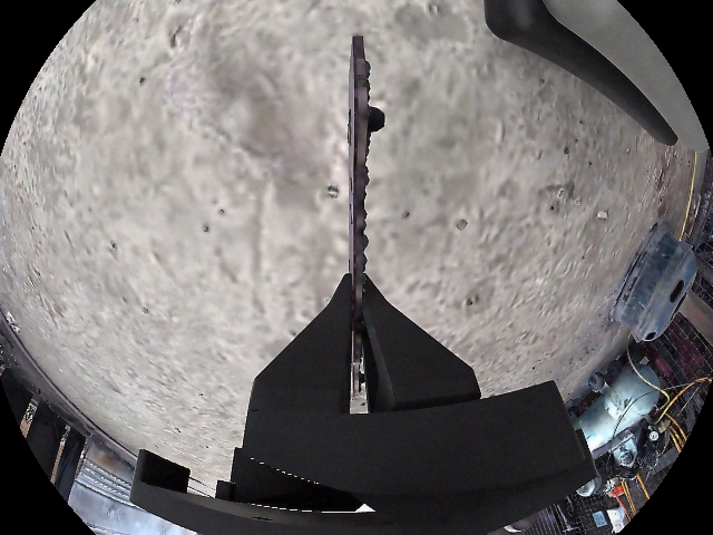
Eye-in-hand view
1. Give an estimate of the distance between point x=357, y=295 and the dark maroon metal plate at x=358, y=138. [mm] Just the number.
52
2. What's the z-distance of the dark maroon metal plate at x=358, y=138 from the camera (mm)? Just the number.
57
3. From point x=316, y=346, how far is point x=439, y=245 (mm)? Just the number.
311
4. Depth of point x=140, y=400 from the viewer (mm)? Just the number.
490
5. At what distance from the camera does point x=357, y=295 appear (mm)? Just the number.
90
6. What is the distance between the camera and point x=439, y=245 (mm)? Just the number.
341
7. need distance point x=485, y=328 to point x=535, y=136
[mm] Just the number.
358
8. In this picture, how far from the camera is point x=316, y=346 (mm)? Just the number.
60
